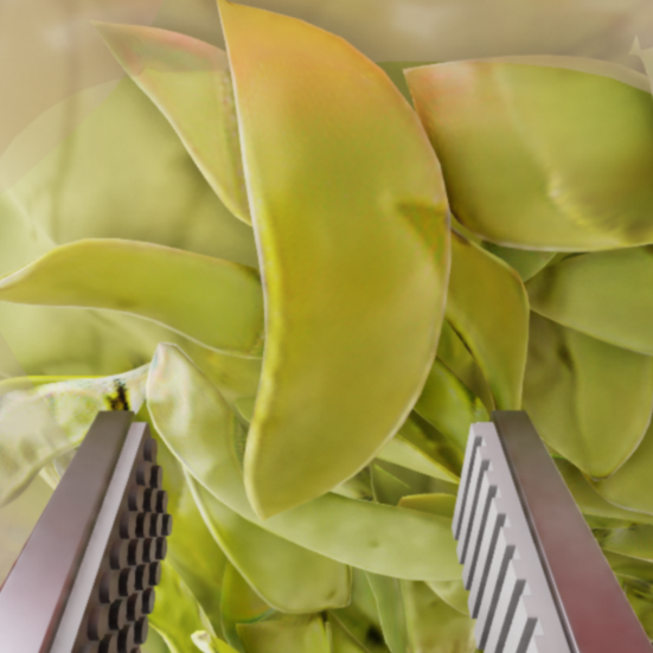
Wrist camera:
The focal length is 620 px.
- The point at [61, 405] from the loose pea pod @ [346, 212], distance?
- 0.079 m.
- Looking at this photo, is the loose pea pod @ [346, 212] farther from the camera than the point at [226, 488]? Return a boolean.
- False
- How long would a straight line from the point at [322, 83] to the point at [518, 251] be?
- 0.047 m.
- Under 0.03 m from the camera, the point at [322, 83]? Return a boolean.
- False
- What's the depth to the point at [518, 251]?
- 0.108 m.
